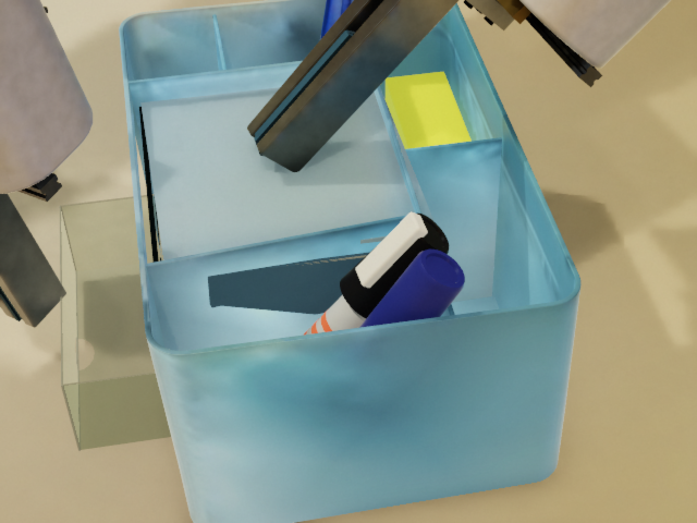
Query: Tell me the distance from the viewpoint to the spot at (41,11).
Result: approx. 346 mm
Query: If I drew a straight line from the spot at (41,11) to the spot at (142,23), how long would it be?
Result: approx. 173 mm
Query: How much distance separates the camera from the spot at (526,394)?
Result: approx. 426 mm
Query: From the camera's point of view, which is nearer: the spot at (301,216) or the spot at (142,23)?
Result: the spot at (301,216)
Query: need distance the spot at (526,394) to the spot at (418,290)
Result: approx. 68 mm
Query: What is the distance between the camera and the spot at (463,118)?
Result: approx. 540 mm
Query: How long would a straight line from the spot at (188,308) to the spot at (301,216) be?
Result: approx. 51 mm
